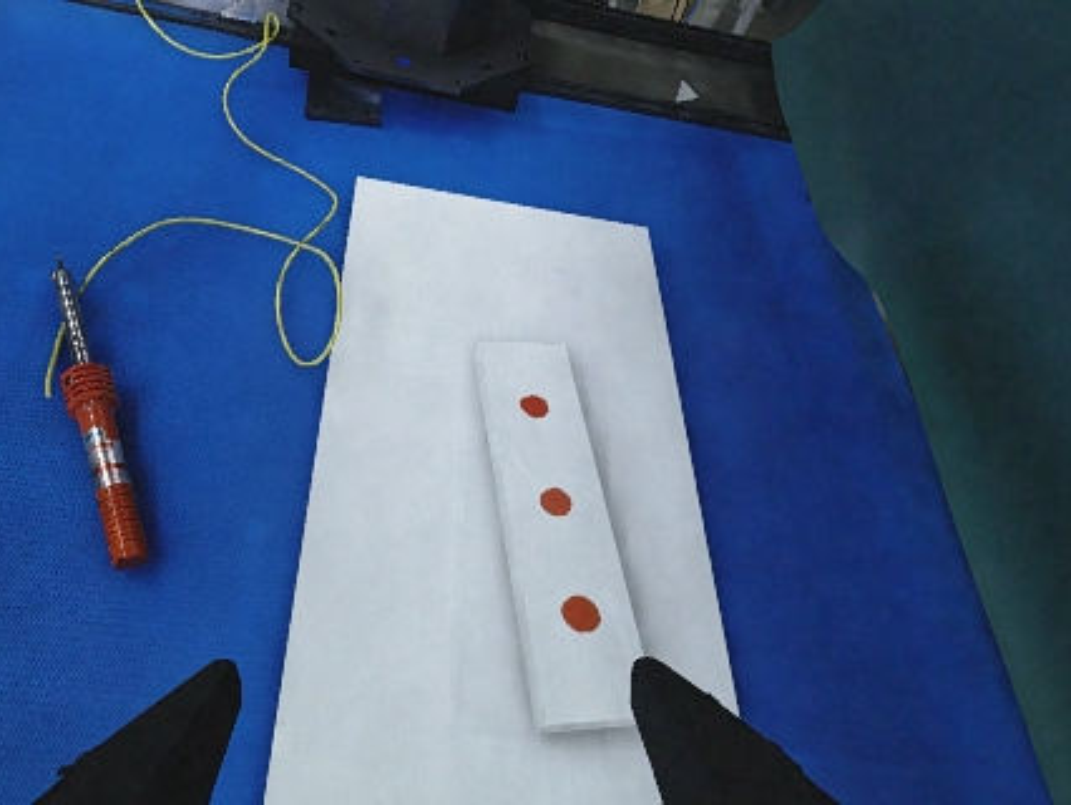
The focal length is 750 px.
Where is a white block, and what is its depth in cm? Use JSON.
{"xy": [546, 436], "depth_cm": 41.8}
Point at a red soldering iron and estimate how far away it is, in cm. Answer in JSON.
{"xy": [96, 396], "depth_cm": 38.5}
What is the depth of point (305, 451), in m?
0.419
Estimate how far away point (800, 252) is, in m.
0.615
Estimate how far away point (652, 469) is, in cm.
44.0
